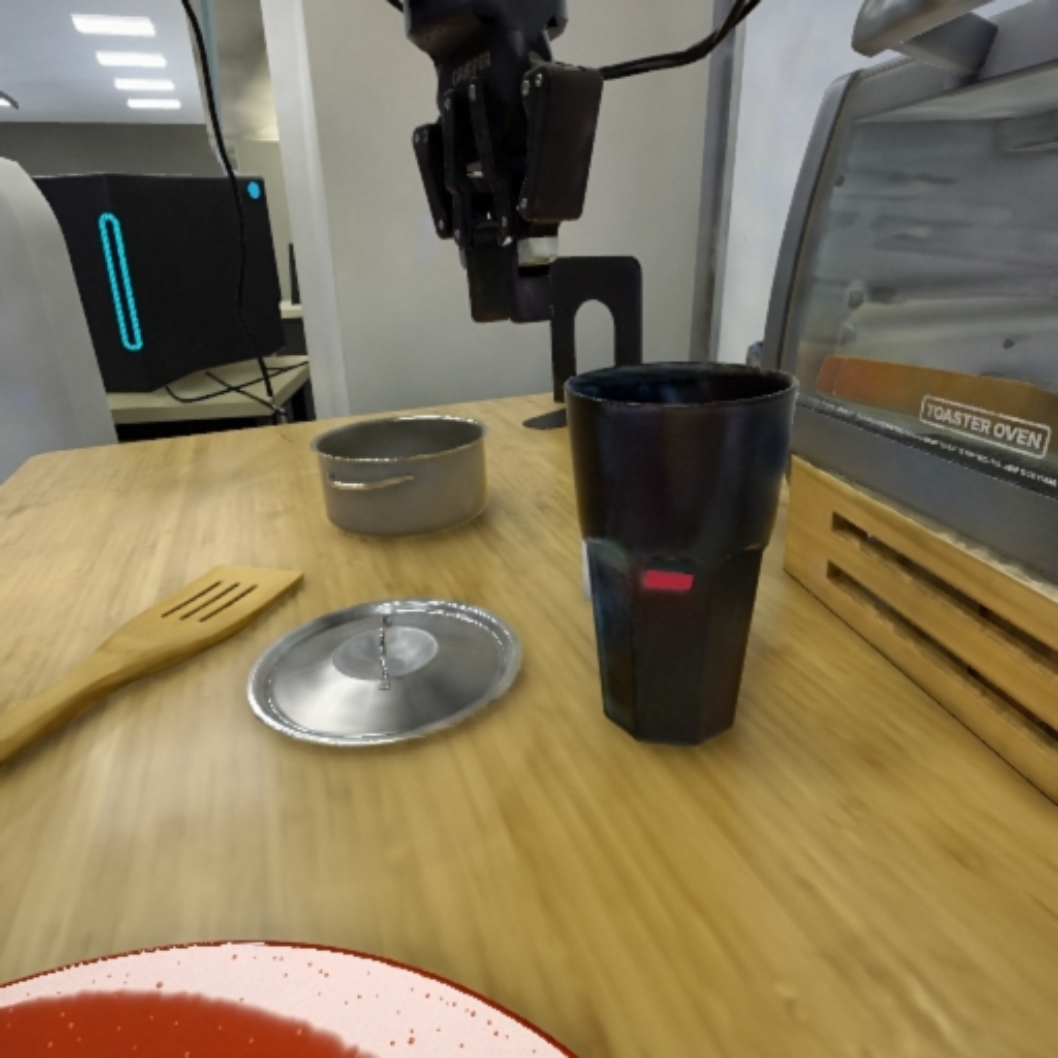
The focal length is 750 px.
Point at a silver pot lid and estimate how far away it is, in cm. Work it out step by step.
Location: (344, 687)
Endpoints: (246, 700), (520, 645)
Span in pixels = sqrt((520 - 246)^2 + (700 - 645)^2) = 279 px
Real span ≈ 11.9 cm
Depth = focal length * real span / span in pixels = 750 * 11.9 / 279 = 32.0 cm
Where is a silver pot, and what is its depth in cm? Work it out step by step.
Location: (424, 494)
Endpoints: (320, 476), (487, 476)
Span in pixels = 487 - 320 = 167 px
Real span ≈ 10.9 cm
Depth = focal length * real span / span in pixels = 750 * 10.9 / 167 = 49.0 cm
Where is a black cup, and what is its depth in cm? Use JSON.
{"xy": [658, 432], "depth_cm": 22.4}
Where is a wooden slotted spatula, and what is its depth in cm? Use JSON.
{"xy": [156, 633], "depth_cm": 36.4}
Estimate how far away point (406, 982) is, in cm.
16.9
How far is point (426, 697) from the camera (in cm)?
30.9
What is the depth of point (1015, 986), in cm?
18.7
